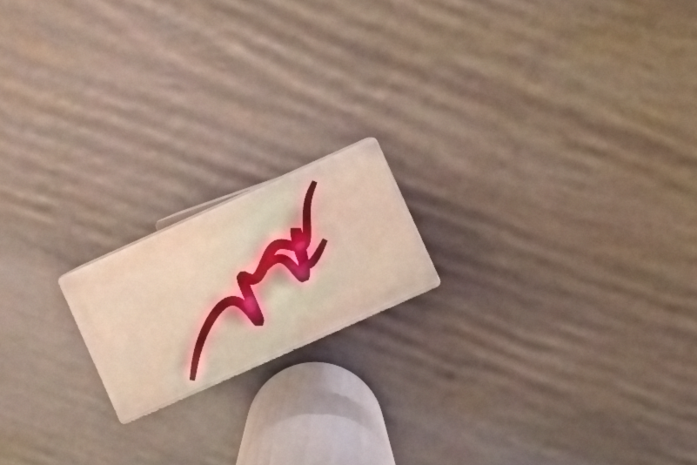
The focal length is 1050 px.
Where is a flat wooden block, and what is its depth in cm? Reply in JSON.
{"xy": [193, 305], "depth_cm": 18.1}
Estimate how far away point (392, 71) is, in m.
0.23
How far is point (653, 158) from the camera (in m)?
0.23
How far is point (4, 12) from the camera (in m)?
0.23
